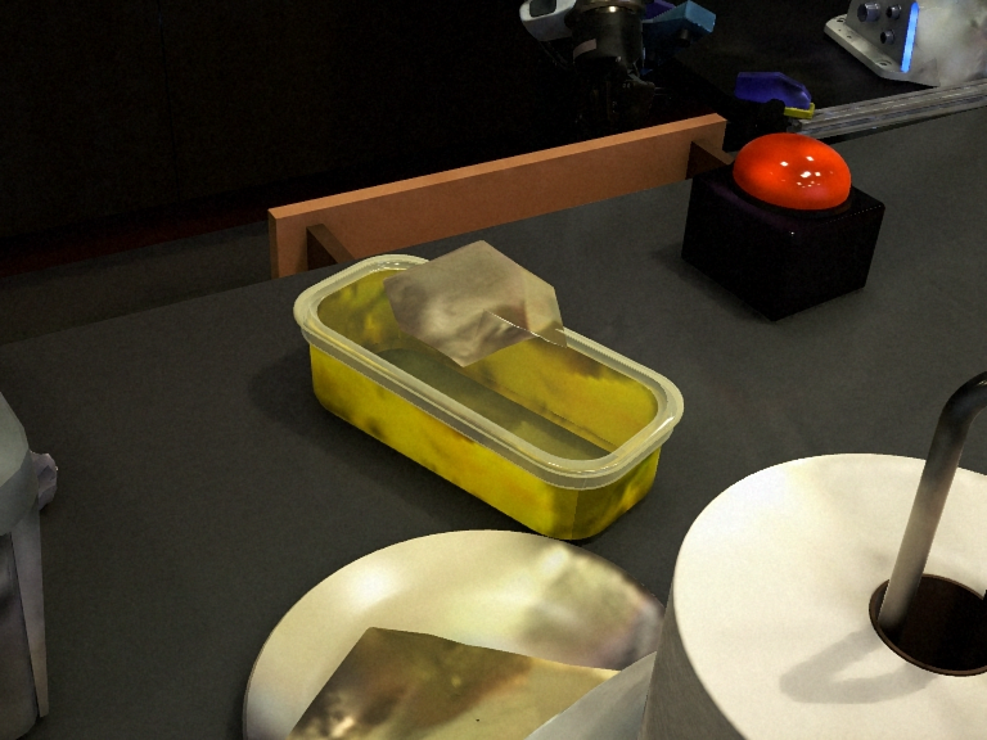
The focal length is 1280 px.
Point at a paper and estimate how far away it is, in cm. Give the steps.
Location: (462, 293)
Endpoints: (395, 319), (553, 288)
Apparent size = √((553 - 395)² + (319 - 288)²) = 161 px
Actual size ≈ 10.4 cm
Depth = focal length × actual size / apparent size = 1280 × 10.4 / 161 = 82.7 cm
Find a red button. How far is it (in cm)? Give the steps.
Location: (775, 253)
Endpoints: (709, 170), (866, 280)
Apparent size = √((866 - 709)² + (280 - 170)²) = 192 px
Actual size ≈ 14.4 cm
Depth = focal length × actual size / apparent size = 1280 × 14.4 / 192 = 96.0 cm
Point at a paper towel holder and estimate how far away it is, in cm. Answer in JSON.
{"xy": [898, 598], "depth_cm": 38.5}
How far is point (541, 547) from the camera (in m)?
0.698
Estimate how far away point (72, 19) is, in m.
2.306
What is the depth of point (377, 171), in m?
2.932
